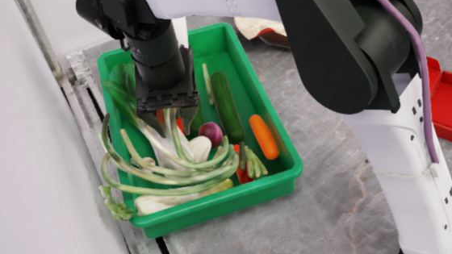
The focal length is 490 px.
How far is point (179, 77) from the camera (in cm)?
63.1
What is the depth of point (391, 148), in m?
0.413
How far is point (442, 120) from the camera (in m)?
0.796
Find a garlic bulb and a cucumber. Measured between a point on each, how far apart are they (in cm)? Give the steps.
Garlic bulb: pixel (203, 143), depth ~ 70.5 cm
Cucumber: pixel (229, 129), depth ~ 76.7 cm
Offset in the image plane ~ 4.0 cm
Depth offset = 76.7 - 70.5 = 6.2 cm
Straight-line distance = sqrt(offset in the image plane**2 + depth offset**2) = sqrt(4.0**2 + 6.2**2) = 7.4 cm
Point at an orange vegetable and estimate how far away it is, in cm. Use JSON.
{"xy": [256, 127], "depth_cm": 76.0}
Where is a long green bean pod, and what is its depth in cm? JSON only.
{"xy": [208, 91], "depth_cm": 84.7}
